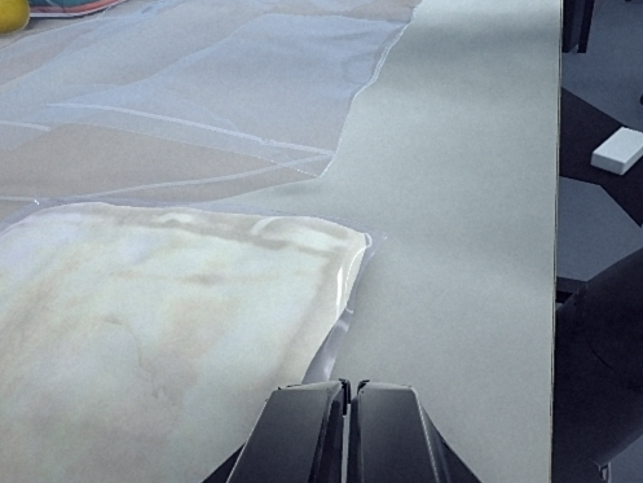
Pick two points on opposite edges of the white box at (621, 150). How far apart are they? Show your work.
Physical size ≈ 11.3 cm
Edges: (609, 138), (634, 162)
Size in the image = √((634 − 609)² + (162 − 138)²) = 35 px
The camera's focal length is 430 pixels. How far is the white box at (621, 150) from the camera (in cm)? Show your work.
Distance from the camera = focal length × physical size / size in the image = 430 × 11.3 / 35 = 138.8 cm
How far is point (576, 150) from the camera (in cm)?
146.7
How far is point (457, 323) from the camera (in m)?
0.112
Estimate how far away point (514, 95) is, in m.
0.209
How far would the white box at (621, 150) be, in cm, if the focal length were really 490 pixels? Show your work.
Distance from the camera = focal length × physical size / size in the image = 490 × 11.3 / 35 = 158.2 cm
